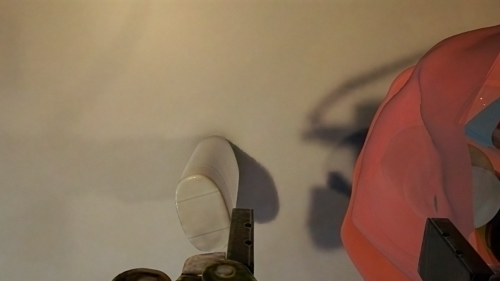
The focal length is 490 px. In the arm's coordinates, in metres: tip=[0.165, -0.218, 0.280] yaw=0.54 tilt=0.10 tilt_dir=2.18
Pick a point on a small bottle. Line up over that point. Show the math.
Small bottle: at (218, 160)
Going straight down, the gripper lands at: (290, 129)
Error right in the picture ≈ -0.049 m
Error up in the picture ≈ -0.008 m
Picture right, in the arm's axes = (cos(yaw), sin(yaw)) = (cos(0.54), sin(0.54)) = (0.858, 0.514)
Picture up, in the arm's axes = (-sin(yaw), cos(yaw)) = (-0.514, 0.858)
Move = error right × picture right + error up × picture up = -0.049 × (0.858, 0.514) + (-0.008) × (-0.514, 0.858) = (-0.038, -0.032) m
Target = tip + move = (0.165, -0.218) + (-0.038, -0.032) = (0.127, -0.250) m
Length of the move = √((-0.038)² + (-0.032)²) = 0.050 m
Lined up before moving (within 0.02 m)? 0.050 ≥ 0.02, so no
